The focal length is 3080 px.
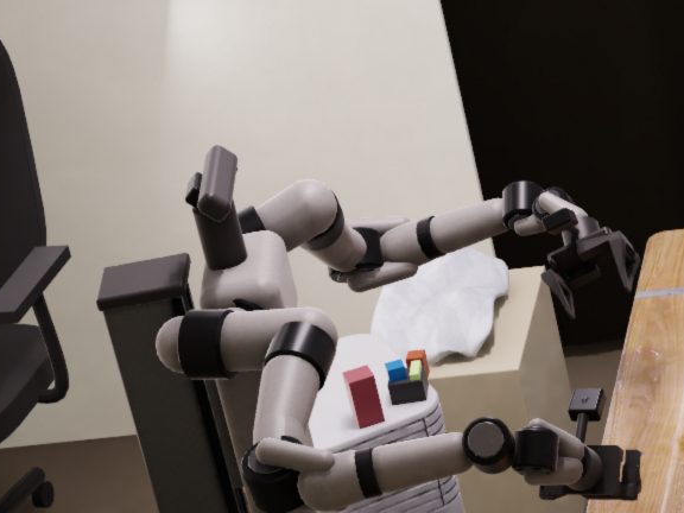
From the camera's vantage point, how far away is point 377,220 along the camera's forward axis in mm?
4759

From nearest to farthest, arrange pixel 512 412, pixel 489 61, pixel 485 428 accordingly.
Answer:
pixel 485 428 < pixel 512 412 < pixel 489 61

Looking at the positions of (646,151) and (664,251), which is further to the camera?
(646,151)

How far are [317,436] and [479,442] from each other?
128.7 cm

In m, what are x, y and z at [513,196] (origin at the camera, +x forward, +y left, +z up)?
(4.636, -0.258, 0.090)

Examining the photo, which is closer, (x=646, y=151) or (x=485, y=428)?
(x=485, y=428)

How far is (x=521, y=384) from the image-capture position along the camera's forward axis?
216.93 inches

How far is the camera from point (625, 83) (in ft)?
20.32

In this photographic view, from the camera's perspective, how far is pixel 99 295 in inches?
171.37

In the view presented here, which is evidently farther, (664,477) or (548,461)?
(664,477)

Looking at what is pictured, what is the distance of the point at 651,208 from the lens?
6.31 m

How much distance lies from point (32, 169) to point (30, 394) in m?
0.44

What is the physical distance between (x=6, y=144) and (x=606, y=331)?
4.465 feet

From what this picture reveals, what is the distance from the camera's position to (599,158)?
6286 millimetres

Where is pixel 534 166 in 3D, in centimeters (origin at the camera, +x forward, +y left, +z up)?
(631.4, -39.5, 18.4)

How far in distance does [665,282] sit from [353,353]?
0.79 meters

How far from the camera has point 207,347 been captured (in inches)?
165.82

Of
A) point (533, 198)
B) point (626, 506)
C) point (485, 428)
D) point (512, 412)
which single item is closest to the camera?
point (485, 428)

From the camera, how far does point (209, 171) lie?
4.30m

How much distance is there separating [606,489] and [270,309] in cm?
57.2

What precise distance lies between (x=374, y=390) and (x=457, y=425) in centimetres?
45.1

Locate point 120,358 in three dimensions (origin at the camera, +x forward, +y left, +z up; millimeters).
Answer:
(4381, 315, -144)

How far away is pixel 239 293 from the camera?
428.4 cm
